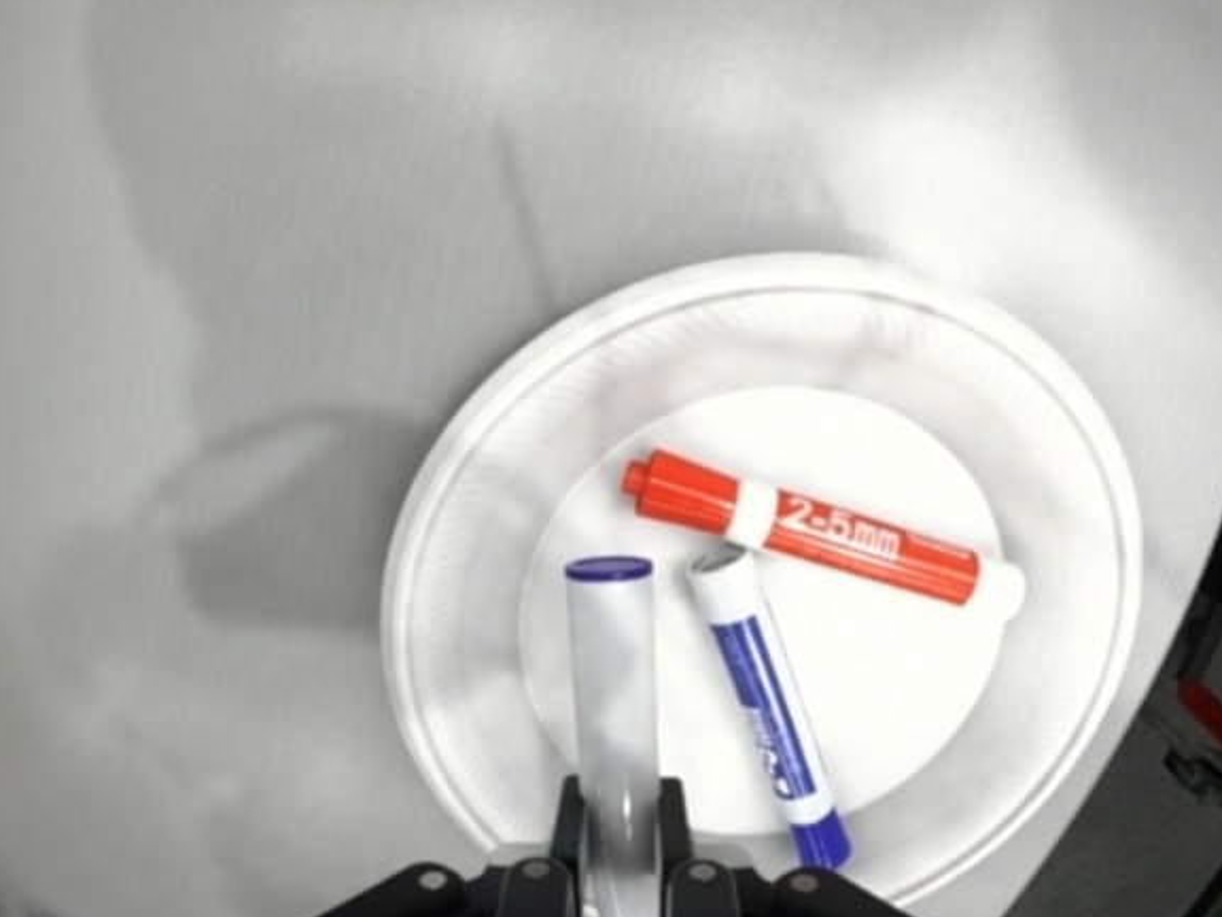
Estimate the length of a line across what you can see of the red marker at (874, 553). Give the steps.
True size ≈ 1.7 cm
Edges: (866, 581), (884, 522)
Apparent size = √((884 − 866)² + (581 − 522)²) = 62 px
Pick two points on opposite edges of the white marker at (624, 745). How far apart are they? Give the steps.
True size ≈ 1.8 cm
Edges: (577, 748), (657, 744)
Apparent size = √((657 − 577)² + (748 − 744)²) = 80 px
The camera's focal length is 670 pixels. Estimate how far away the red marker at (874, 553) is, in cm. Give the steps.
Distance from the camera = focal length × true size / apparent size = 670 × 1.7 / 62 = 18.4 cm
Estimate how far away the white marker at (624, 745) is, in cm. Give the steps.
Distance from the camera = focal length × true size / apparent size = 670 × 1.8 / 80 = 15.1 cm
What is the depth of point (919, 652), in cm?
19.6
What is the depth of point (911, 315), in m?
0.144
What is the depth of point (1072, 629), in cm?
17.4
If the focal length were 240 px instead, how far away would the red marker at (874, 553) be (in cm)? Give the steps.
Distance from the camera = focal length × true size / apparent size = 240 × 1.7 / 62 = 6.6 cm
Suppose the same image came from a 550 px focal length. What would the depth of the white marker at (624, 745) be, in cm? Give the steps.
Distance from the camera = focal length × true size / apparent size = 550 × 1.8 / 80 = 12.4 cm
